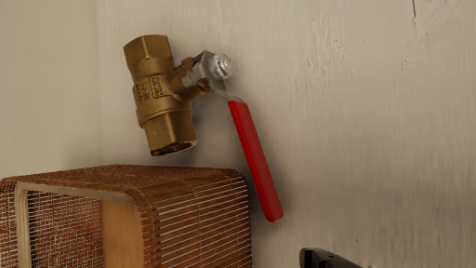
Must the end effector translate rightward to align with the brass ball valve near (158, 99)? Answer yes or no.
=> No
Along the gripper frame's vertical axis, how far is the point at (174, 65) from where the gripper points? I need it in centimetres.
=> Move the gripper 6.5 centimetres up.
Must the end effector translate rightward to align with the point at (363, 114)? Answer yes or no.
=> Yes
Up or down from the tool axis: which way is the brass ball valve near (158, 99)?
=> Shift up.
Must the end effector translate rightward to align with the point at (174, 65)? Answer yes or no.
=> No
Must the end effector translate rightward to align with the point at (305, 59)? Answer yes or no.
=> Yes
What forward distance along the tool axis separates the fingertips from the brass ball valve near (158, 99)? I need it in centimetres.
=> 8.0 centimetres in the pointing direction.
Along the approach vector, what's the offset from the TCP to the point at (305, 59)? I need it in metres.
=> Close to 0.062 metres.
